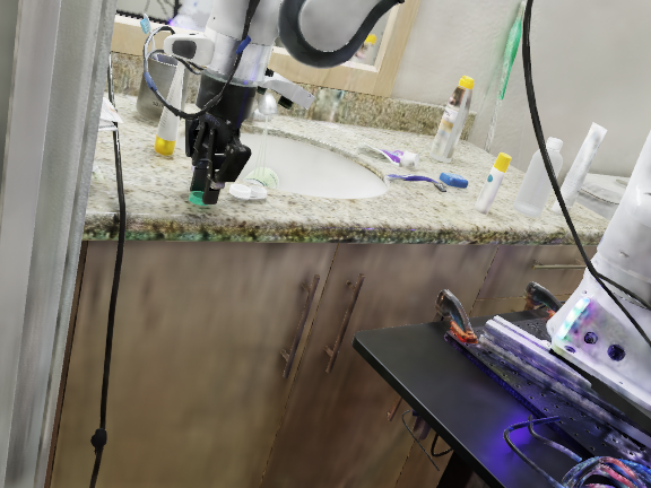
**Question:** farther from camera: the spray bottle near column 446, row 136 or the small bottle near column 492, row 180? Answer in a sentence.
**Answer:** The spray bottle sits farther back.

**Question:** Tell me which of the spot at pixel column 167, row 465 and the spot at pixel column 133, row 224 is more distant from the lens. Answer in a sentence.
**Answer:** The spot at pixel column 167, row 465 is the farther one.

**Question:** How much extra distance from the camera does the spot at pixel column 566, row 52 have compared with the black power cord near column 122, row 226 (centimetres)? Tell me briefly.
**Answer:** Estimated 109.9 cm.

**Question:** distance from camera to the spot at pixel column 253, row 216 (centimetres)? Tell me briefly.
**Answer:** 94.1 cm or so.

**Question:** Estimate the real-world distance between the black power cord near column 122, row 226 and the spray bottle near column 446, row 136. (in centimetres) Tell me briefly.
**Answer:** approx 91.2 cm

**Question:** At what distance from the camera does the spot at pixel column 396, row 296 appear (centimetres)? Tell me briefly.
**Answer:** Maybe 121.7 cm.

